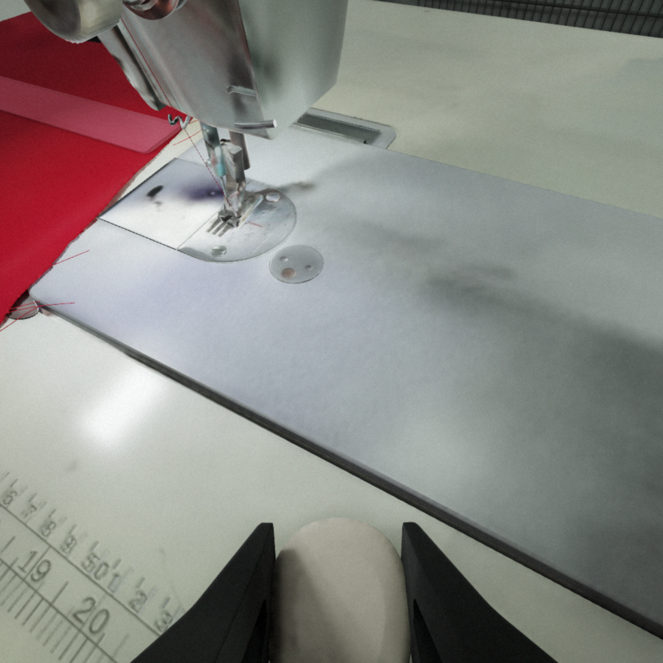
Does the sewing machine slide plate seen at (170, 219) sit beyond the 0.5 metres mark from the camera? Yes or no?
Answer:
no
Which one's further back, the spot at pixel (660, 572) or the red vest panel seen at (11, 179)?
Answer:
red vest panel seen at (11, 179)
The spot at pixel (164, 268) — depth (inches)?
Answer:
8
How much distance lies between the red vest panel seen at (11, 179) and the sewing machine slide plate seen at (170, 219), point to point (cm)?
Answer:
11
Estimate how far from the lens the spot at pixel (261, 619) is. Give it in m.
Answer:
0.09
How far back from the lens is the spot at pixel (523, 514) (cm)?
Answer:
14
